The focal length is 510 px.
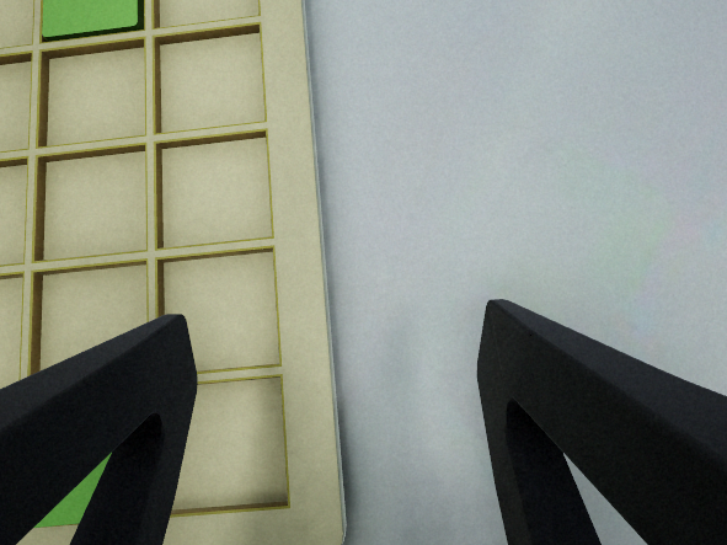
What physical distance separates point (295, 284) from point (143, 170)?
49mm

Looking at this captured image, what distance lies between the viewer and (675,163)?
0.121m

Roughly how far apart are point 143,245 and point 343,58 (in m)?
0.069

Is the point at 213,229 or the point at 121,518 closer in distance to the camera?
the point at 121,518

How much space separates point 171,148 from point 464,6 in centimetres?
8.3

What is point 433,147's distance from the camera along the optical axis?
125mm

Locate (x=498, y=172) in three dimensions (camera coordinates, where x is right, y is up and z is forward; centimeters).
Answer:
(3.2, 2.4, 12.3)

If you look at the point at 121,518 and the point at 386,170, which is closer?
the point at 121,518

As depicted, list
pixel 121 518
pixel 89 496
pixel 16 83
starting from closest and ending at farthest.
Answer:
pixel 121 518 < pixel 89 496 < pixel 16 83

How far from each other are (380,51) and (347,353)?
7.7cm

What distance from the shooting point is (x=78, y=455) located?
4.7cm

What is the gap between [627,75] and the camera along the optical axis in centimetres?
12.6

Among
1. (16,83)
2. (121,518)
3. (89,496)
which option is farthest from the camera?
(16,83)

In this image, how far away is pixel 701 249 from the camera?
117 millimetres

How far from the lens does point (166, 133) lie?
12.1 cm

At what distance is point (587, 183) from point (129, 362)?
4.20 inches

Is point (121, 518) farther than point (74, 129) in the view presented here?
No

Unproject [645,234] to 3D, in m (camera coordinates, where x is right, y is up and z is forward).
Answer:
(0.065, 0.009, 0.119)

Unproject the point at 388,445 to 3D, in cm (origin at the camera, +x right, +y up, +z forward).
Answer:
(0.5, -3.8, 11.3)

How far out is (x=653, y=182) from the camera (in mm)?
121

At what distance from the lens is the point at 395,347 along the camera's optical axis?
117 millimetres

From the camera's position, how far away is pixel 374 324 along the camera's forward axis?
0.118m

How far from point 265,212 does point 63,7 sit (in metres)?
0.076
